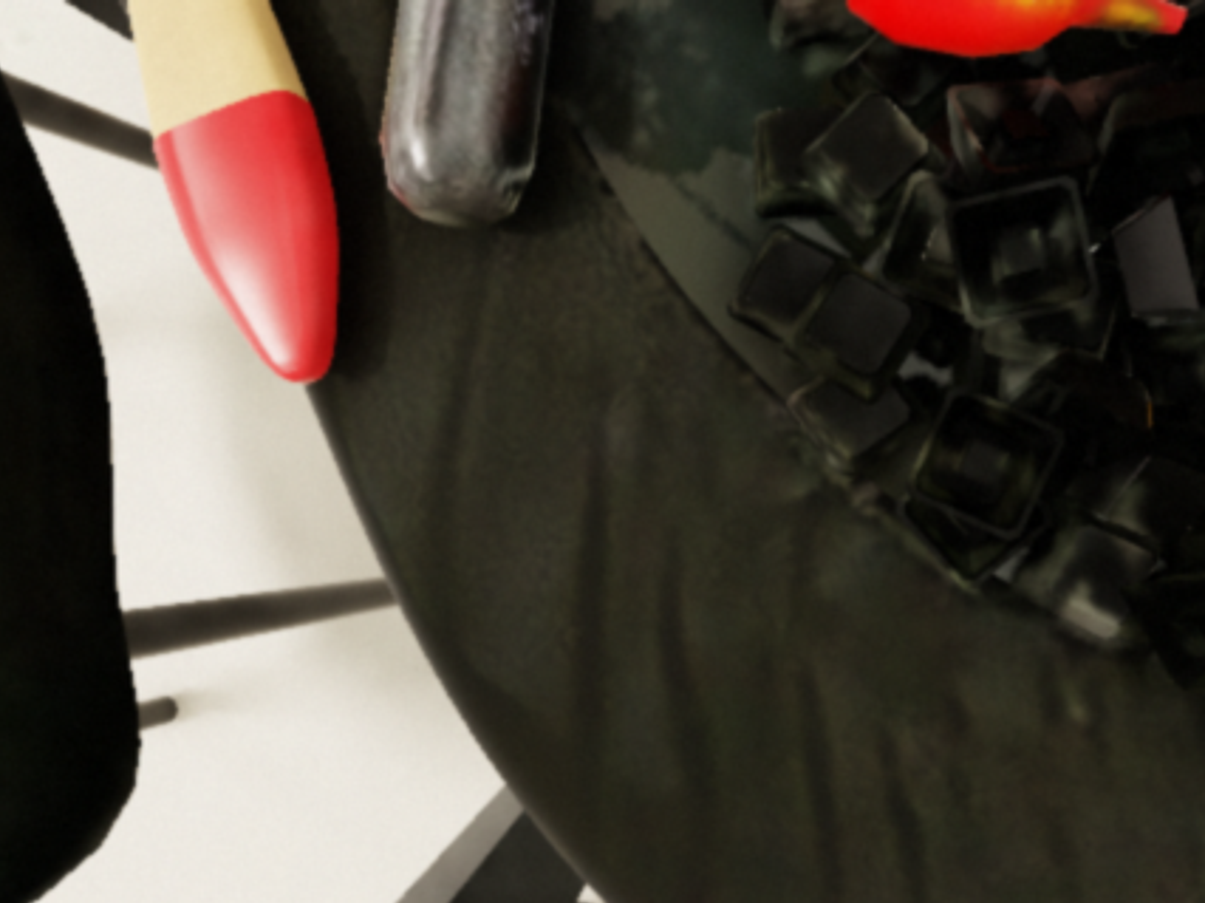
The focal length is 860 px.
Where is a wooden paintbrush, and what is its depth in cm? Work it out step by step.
Position in the image: (253, 225)
Edges: (172, 203), (327, 164)
Size in the image = sqrt((327 - 172)^2 + (203 - 164)^2) = 160 px
Actual size: about 2.7 cm
Depth = focal length * actual size / size in the image = 860 * 2.7 / 160 = 14.5 cm
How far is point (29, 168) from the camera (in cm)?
25.4
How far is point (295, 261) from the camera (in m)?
0.146
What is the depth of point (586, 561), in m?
0.151
